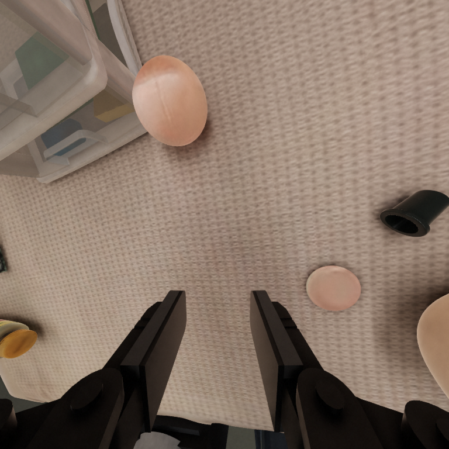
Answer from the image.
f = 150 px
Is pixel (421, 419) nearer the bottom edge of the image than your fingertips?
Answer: yes
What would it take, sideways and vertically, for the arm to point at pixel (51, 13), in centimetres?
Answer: left: 9.4cm, then up: 15.9cm
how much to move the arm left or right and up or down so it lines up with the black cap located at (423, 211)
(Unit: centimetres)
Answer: right: 15.2cm, then up: 4.7cm
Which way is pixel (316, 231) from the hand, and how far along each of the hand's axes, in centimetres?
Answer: right: 9.8cm, then up: 2.4cm, then forward: 8.6cm
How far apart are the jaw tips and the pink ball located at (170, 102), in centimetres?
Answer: 14.3cm
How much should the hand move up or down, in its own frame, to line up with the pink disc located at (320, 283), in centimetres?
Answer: down: 3.0cm
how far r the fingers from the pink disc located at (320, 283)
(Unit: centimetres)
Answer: 13.3cm
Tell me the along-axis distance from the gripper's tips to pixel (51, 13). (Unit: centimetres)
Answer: 3.6cm
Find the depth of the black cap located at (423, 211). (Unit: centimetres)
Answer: 11.1cm
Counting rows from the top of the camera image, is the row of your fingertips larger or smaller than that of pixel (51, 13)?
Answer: larger
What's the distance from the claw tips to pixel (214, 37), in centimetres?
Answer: 24.0cm
